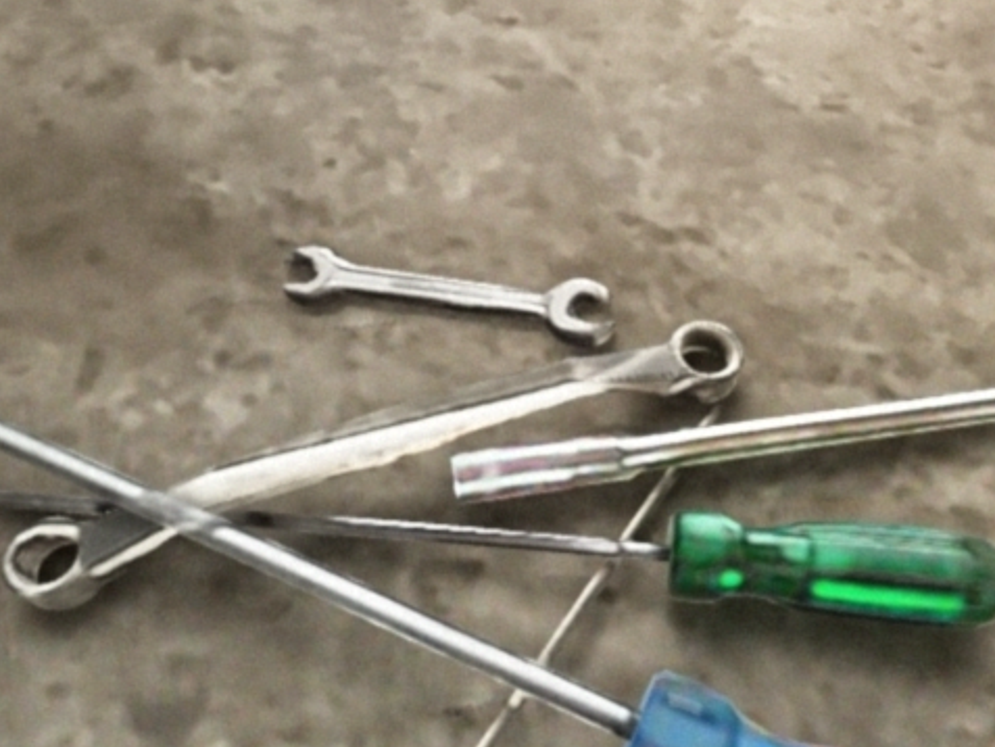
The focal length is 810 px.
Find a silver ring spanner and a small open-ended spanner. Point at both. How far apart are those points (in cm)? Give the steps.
Silver ring spanner: at (464, 405), depth ≈ 22.9 cm
Small open-ended spanner: at (359, 280), depth ≈ 26.9 cm
Difference across the image ≈ 6.0 cm
Depth difference = 26.9 − 22.9 = 4.0 cm
Straight-line distance = √(difference across the image² + depth difference²) = √(6.0² + 4.0²) = 7.2 cm
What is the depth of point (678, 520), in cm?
21.8
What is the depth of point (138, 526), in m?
0.21
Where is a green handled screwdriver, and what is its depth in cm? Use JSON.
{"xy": [937, 562], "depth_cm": 21.3}
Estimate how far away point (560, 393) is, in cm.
23.2
